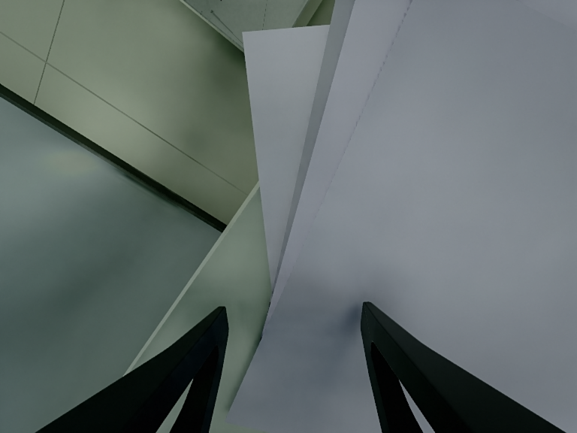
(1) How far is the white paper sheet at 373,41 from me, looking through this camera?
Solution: 0.075m
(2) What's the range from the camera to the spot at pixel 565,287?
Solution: 0.106m
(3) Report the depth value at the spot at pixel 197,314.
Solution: 0.123m
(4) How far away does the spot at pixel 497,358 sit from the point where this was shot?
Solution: 0.122m
